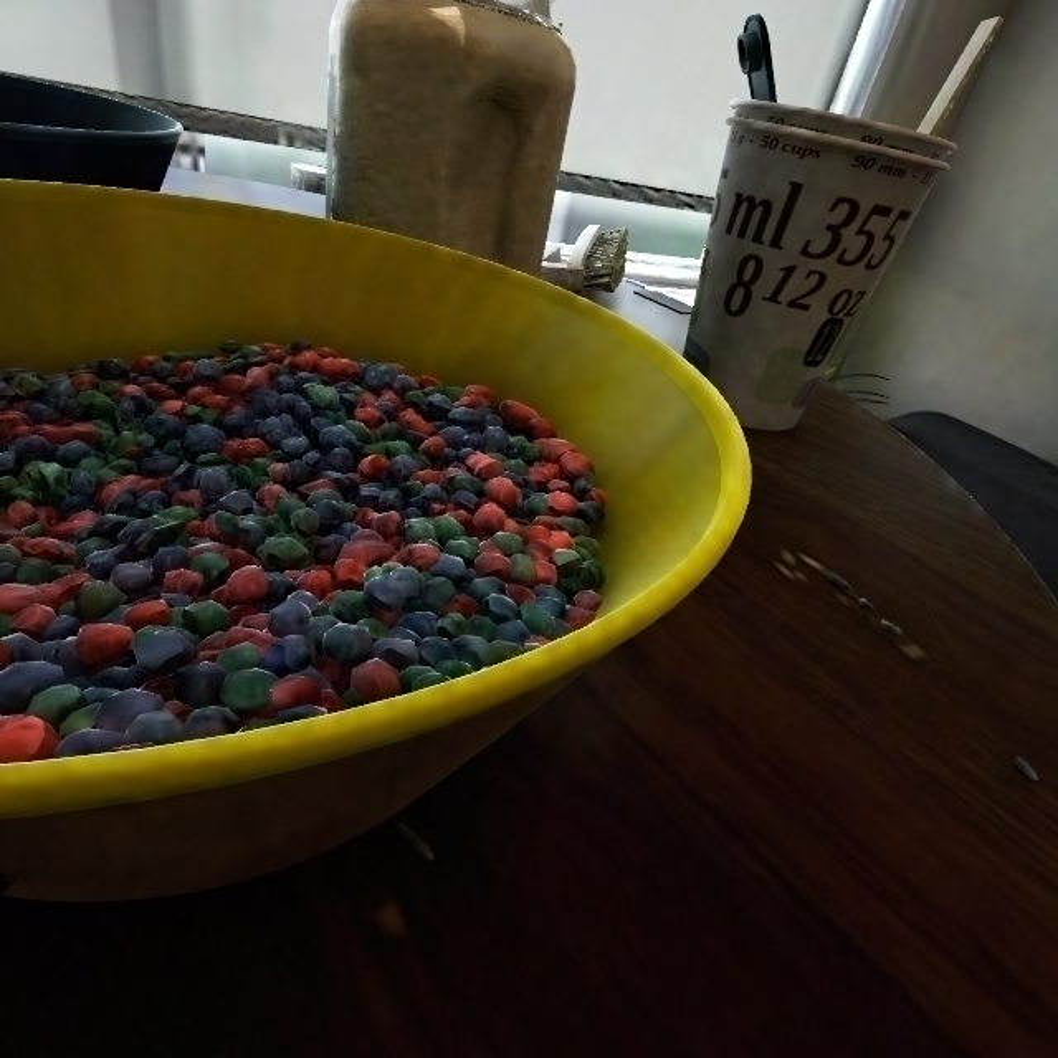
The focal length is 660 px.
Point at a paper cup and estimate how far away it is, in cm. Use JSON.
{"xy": [774, 232], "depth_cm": 25.4}
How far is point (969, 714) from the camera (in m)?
0.162
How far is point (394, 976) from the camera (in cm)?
9.2
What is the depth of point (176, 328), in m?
0.169
